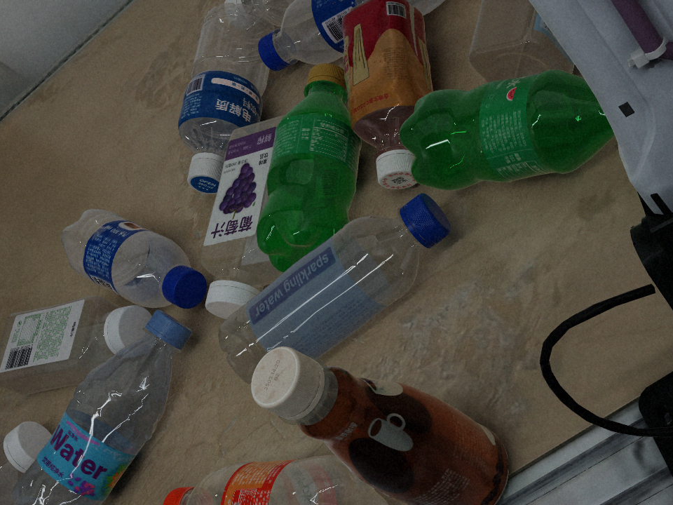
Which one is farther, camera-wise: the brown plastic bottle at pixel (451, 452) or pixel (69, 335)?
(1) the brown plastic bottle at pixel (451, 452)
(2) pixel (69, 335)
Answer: (2)
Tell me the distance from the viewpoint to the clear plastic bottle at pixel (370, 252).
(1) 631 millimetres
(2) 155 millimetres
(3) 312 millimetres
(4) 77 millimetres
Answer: (1)
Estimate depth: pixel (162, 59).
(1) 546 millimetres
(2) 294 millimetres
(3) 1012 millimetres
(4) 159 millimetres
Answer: (3)
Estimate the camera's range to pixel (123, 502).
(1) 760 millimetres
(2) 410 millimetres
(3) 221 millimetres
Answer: (1)
